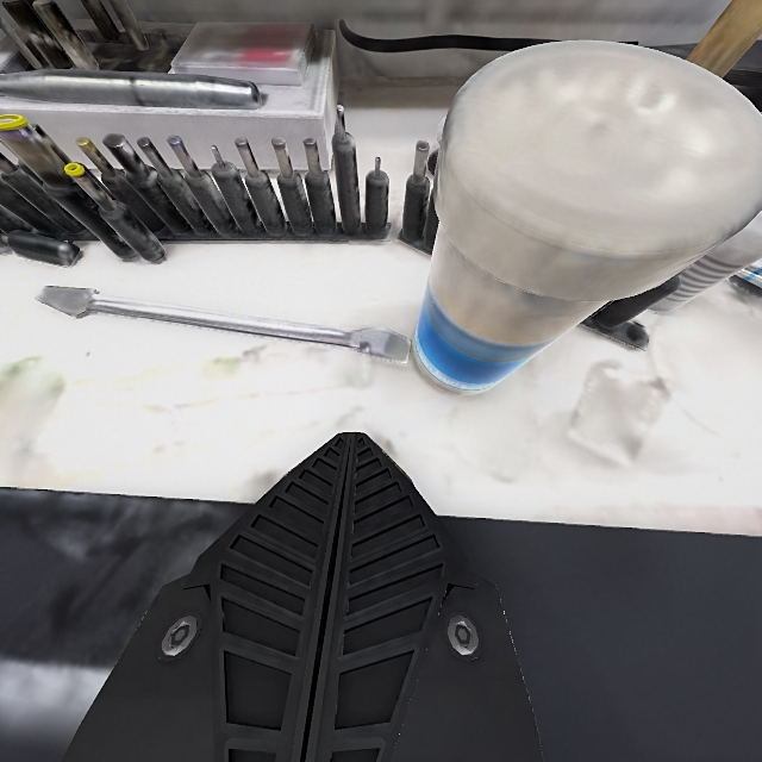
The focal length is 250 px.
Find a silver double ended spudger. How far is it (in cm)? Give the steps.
Position in the image: (60, 297)
Edge pixels: (37, 294), (410, 346)
Apparent size = sqrt((410 - 37)^2 + (346 - 294)^2) = 377 px
Physical size ≈ 17.9 cm
Distance from the camera = focal length * physical size / apparent size = 250 * 17.9 / 377 = 11.9 cm
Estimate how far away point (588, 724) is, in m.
0.07
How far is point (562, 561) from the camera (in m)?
0.08
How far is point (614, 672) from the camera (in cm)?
7.3
